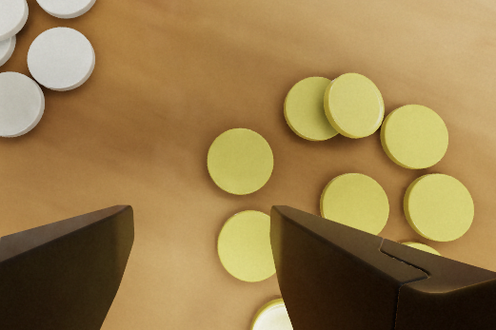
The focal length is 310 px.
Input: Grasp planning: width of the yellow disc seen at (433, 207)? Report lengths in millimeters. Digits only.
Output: 29
